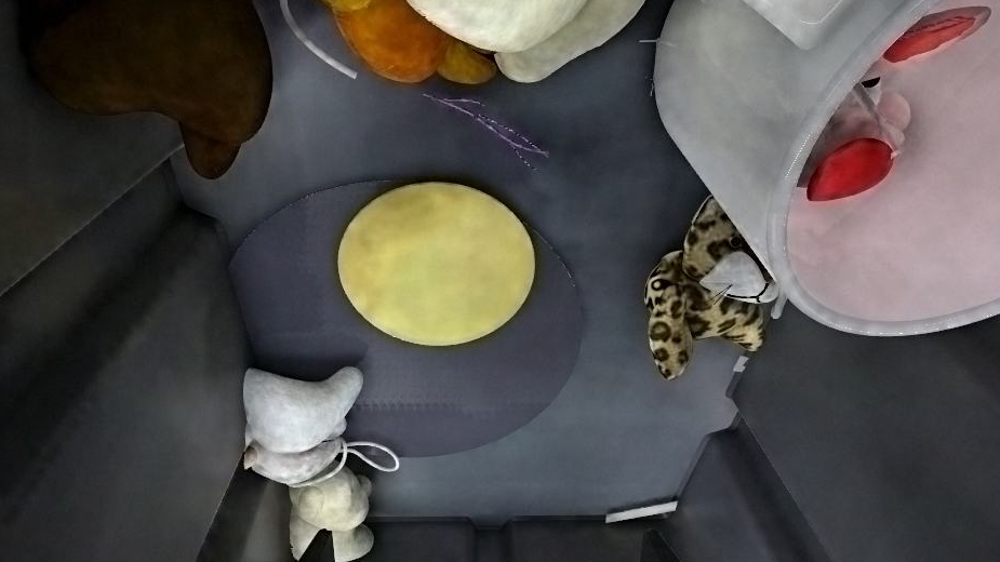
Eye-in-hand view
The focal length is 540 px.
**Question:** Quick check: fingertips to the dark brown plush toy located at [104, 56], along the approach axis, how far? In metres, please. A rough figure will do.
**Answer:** Still 0.01 metres.

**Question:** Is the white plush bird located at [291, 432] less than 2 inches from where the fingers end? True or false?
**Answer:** false

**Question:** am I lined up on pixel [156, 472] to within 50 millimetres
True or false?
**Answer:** false

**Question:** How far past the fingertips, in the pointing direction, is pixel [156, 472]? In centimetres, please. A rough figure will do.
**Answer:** Looks like 3 centimetres.

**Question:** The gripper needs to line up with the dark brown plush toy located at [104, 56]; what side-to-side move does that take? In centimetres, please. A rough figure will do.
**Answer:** 7 centimetres to the left or so.

